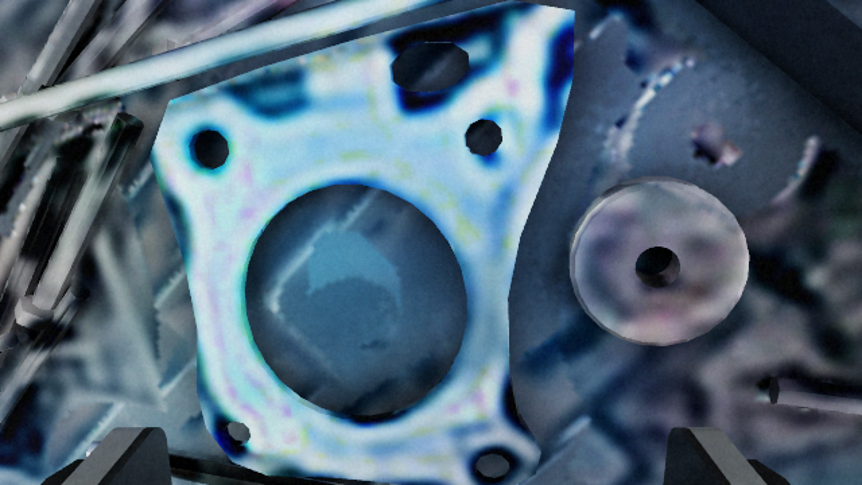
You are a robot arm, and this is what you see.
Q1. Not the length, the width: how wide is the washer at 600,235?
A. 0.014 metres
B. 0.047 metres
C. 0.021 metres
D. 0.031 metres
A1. D

